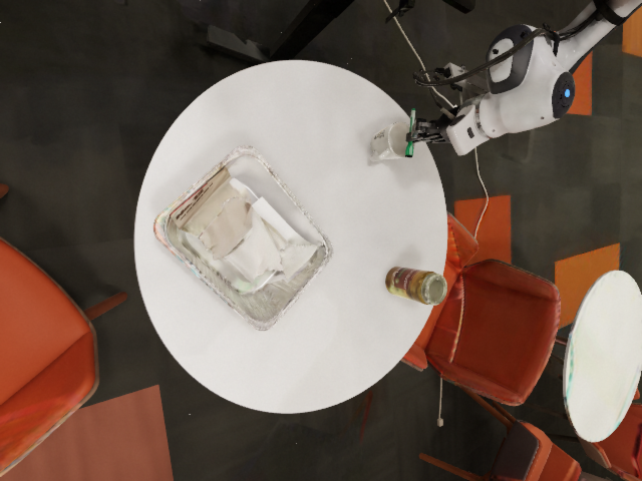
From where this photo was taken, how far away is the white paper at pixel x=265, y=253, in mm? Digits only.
780
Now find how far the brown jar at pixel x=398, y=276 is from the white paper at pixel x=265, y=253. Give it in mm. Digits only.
396
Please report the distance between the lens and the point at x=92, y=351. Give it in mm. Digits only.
860
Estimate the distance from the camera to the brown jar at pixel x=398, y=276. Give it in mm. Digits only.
962
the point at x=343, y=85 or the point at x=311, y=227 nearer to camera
point at x=311, y=227
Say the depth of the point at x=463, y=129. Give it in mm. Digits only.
664
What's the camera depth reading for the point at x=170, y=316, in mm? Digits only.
724
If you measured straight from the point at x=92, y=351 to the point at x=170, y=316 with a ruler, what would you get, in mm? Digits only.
311
